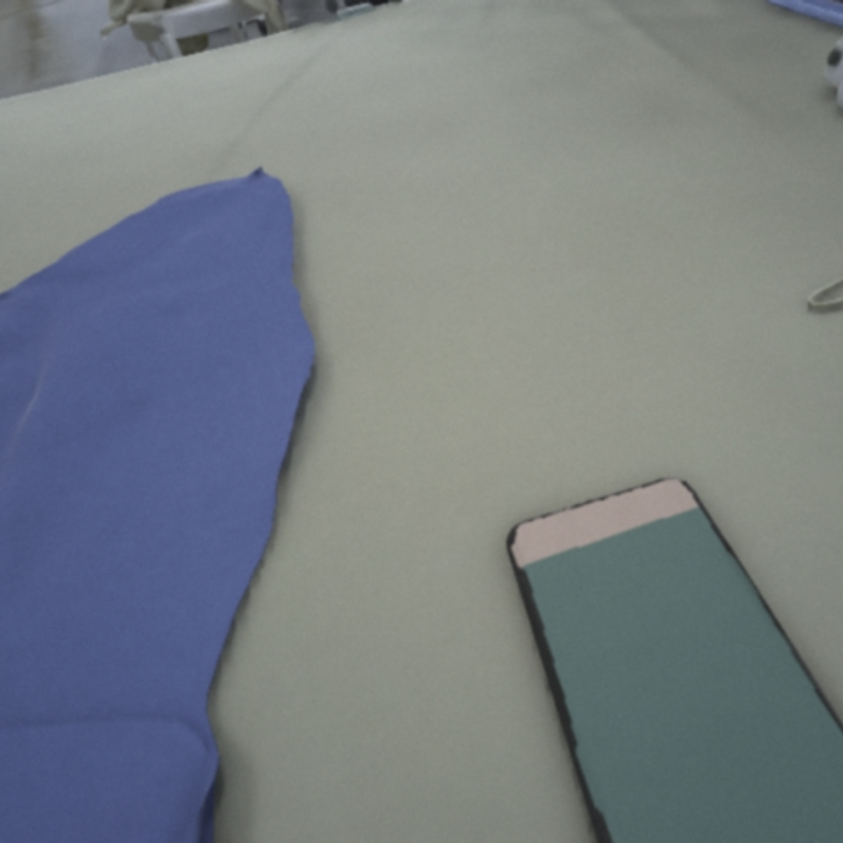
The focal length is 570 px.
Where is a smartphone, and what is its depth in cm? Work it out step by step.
Location: (747, 740)
Edge pixels: (562, 730), (800, 656)
Size in the image = sqrt((800 - 562)^2 + (730 - 656)^2) = 249 px
Real size: about 7.4 cm
Depth = focal length * real size / size in the image = 570 * 7.4 / 249 = 16.9 cm
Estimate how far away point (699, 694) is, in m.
0.163
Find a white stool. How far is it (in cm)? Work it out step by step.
Location: (190, 25)
Edge pixels: (135, 40), (259, 15)
Size in the image = sqrt((259 - 135)^2 + (40 - 15)^2) = 126 px
Real size: about 27.6 cm
Depth = focal length * real size / size in the image = 570 * 27.6 / 126 = 124.9 cm
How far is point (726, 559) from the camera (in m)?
0.191
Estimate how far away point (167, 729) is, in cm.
18.0
